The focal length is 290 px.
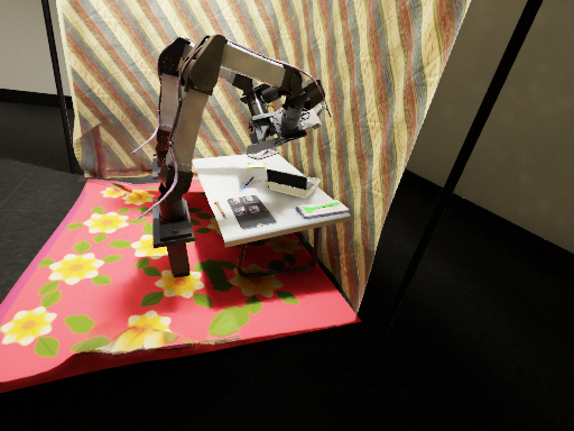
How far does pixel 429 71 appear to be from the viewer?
624 millimetres

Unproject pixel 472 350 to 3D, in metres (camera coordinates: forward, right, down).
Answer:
(0.828, 0.530, 0.386)

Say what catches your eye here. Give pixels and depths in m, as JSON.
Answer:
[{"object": "plastic box", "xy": [284, 190], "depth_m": 1.006}]

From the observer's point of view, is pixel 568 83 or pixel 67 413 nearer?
pixel 67 413

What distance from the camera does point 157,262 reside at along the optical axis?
2.966ft

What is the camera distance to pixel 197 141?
148.1 centimetres

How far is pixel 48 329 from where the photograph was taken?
652mm

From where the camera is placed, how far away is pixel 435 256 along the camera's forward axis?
1277mm

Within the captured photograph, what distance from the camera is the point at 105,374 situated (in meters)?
0.598

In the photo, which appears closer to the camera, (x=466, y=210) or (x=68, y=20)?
(x=68, y=20)

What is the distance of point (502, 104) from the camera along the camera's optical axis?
1.567 metres

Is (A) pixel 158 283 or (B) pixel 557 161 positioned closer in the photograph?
(A) pixel 158 283

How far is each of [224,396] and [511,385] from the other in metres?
0.725

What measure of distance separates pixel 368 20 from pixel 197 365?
3.299ft

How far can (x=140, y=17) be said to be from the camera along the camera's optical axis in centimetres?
117.0

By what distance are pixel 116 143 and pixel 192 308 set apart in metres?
0.990

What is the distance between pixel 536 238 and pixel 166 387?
1722 mm

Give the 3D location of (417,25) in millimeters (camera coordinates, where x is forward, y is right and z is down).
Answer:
(674, 304, -442)
